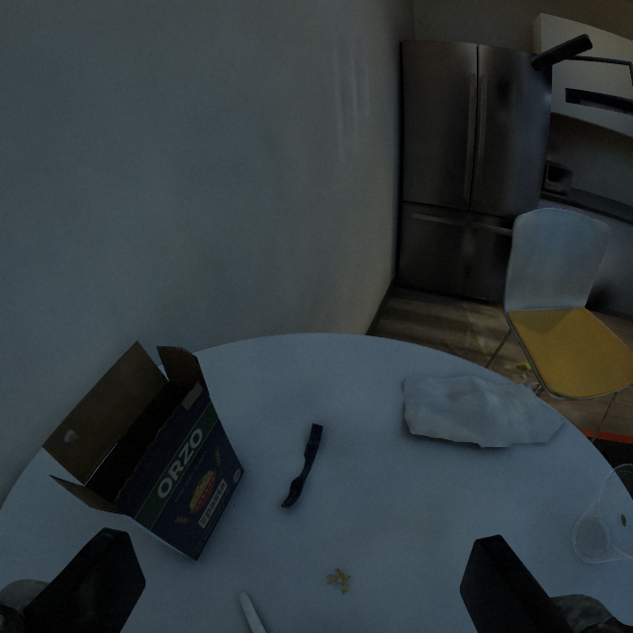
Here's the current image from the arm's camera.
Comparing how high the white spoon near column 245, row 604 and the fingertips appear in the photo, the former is lower.
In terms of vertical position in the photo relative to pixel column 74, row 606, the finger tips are further up.
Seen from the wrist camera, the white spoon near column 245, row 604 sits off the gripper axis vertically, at 18 cm down.
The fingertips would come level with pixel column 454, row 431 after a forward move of 24 cm.
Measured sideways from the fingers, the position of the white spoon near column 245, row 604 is 5 cm left.
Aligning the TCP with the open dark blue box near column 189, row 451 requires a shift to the left.
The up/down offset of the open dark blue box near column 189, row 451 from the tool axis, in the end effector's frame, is 4 cm down.
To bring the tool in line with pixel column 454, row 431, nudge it right.
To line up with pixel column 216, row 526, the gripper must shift left.
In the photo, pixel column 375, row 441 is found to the right of the gripper.
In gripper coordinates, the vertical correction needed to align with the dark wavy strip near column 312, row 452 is 9 cm down.
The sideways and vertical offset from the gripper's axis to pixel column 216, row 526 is 9 cm left and 14 cm down.
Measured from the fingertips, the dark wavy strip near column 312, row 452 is 26 cm away.
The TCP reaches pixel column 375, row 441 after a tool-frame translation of 7 cm right, 8 cm down and 25 cm forward.
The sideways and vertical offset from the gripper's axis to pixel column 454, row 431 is 15 cm right and 7 cm down.
